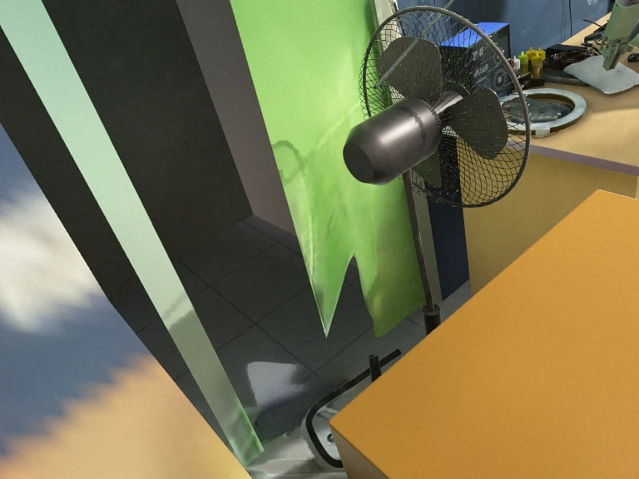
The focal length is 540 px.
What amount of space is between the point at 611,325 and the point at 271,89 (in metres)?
0.847

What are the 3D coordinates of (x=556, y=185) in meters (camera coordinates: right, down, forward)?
(0.618, -0.142, 1.398)

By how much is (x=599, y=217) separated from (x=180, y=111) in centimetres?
207.3

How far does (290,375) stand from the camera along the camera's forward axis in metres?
1.918

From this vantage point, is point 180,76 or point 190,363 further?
point 180,76

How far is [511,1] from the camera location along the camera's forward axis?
1716 millimetres

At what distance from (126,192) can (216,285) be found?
136.4 centimetres

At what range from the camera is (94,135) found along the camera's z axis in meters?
1.065

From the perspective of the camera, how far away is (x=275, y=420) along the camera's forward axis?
1.773 m

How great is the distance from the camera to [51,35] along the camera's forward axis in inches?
37.93

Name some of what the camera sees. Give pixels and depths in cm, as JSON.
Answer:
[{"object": "standing fan", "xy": [423, 114], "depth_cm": 95.9}, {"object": "white ring lamp", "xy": [540, 130], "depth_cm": 134.6}]

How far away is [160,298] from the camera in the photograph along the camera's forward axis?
1280 mm

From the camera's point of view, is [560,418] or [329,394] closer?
[560,418]

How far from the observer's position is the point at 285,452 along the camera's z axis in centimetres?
166.4

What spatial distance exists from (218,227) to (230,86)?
0.782 m

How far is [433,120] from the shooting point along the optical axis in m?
0.965

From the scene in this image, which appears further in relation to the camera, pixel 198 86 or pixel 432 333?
pixel 198 86

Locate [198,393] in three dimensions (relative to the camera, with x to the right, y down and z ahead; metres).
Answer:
(-0.441, 0.563, 1.951)
